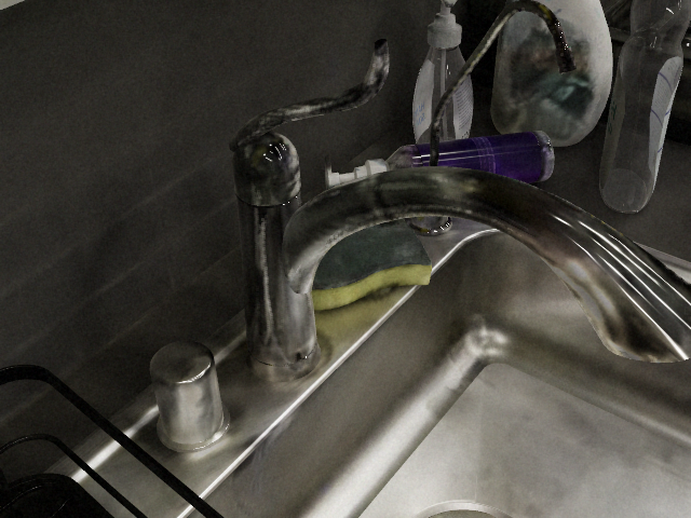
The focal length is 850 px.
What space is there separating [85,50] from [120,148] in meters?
0.077

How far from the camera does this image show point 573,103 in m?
0.815

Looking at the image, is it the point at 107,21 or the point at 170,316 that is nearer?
the point at 107,21

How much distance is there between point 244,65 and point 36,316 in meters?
0.248

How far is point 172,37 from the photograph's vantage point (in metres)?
0.593

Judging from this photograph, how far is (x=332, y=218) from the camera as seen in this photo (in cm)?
50.2

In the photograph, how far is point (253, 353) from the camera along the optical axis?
0.606m

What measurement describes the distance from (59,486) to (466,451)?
14.17 inches

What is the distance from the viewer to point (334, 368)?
61.9 cm

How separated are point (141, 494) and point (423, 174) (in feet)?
0.882

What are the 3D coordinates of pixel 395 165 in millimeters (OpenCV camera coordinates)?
(45, -83, 754)

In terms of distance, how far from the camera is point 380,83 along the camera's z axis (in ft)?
1.488

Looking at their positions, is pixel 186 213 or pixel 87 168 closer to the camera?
pixel 87 168

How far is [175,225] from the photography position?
0.666 meters

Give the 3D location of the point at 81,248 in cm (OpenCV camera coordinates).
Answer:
(-18.4, -0.7, 59.3)

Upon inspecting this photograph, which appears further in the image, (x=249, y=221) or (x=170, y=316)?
(x=170, y=316)

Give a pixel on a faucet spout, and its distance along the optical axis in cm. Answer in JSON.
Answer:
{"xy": [648, 328], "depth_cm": 39.7}

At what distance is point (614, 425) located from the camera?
0.733 meters
